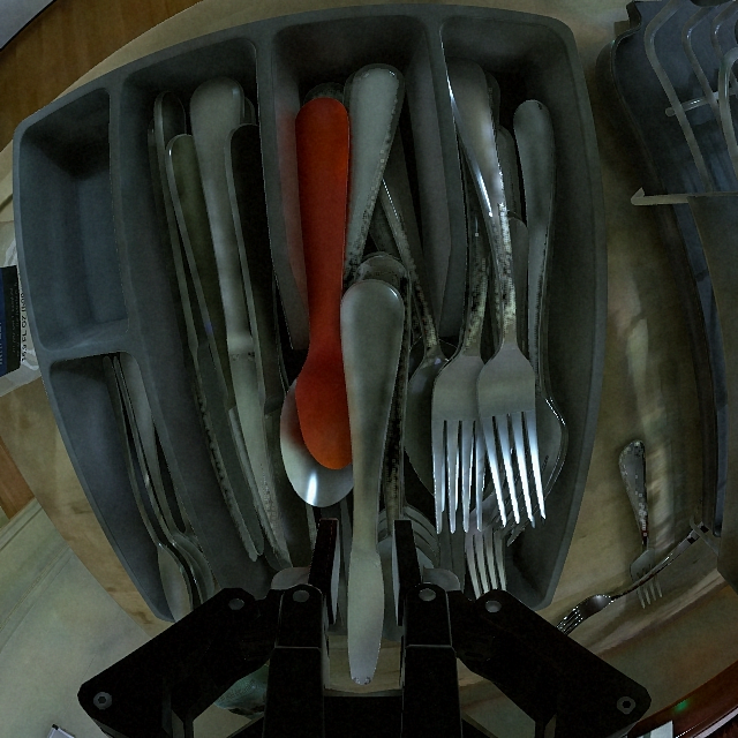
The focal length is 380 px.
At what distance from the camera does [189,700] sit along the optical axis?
0.067 metres

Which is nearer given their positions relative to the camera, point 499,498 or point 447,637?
point 447,637

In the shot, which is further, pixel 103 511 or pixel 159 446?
pixel 159 446

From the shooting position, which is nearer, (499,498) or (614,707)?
(614,707)

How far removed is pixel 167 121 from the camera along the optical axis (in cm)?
12.2

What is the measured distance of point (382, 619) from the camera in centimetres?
17.4

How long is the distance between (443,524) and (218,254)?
0.174 m

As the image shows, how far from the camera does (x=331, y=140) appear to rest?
133mm

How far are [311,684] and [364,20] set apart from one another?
19.8 cm

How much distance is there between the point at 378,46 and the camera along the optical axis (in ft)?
0.383

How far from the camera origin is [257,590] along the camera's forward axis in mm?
209

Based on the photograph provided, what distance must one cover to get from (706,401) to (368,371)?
0.201 m

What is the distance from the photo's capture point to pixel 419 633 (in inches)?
3.11

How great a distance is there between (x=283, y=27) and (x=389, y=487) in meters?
0.192

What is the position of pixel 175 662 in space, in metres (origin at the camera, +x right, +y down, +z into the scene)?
(-0.046, 0.070, 0.064)

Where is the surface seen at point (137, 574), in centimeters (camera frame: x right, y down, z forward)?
(-14.2, 12.6, 18.0)

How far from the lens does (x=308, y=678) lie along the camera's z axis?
0.203 feet
